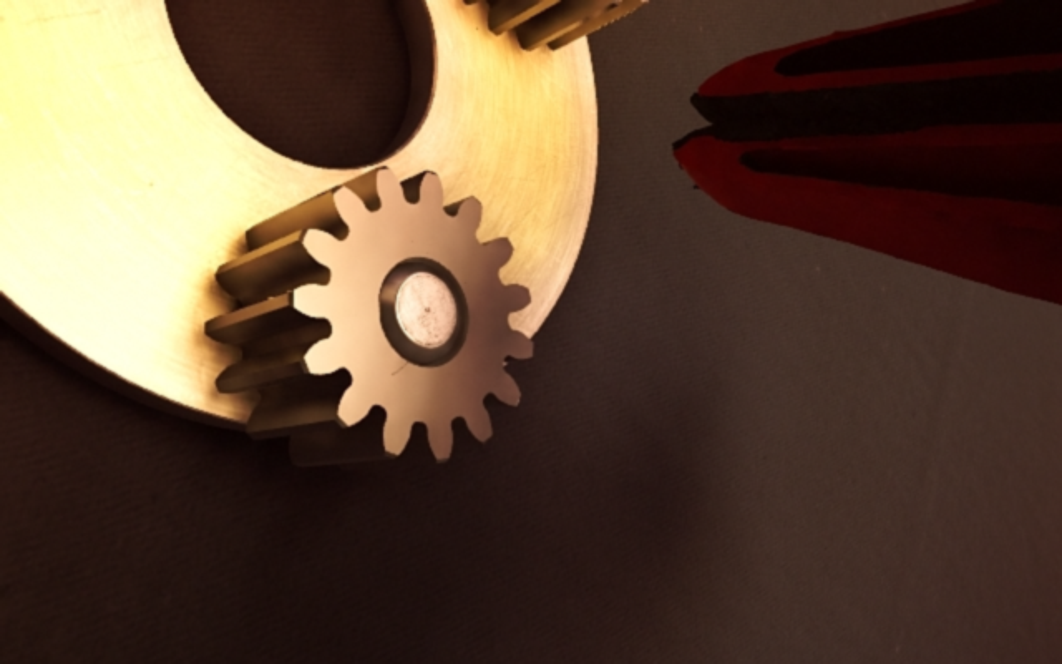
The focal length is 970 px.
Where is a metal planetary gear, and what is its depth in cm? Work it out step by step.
Pixel: (286, 334)
Opposite edges: (231, 393), (499, 275)
Size in pixels = sqrt((499 - 231)**2 + (393 - 275)**2) = 293 px
True size ~ 4.2 cm
Depth = focal length * true size / size in pixels = 970 * 4.2 / 293 = 13.9 cm
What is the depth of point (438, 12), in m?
0.182
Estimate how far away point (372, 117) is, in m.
0.178
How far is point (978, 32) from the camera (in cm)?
11.6
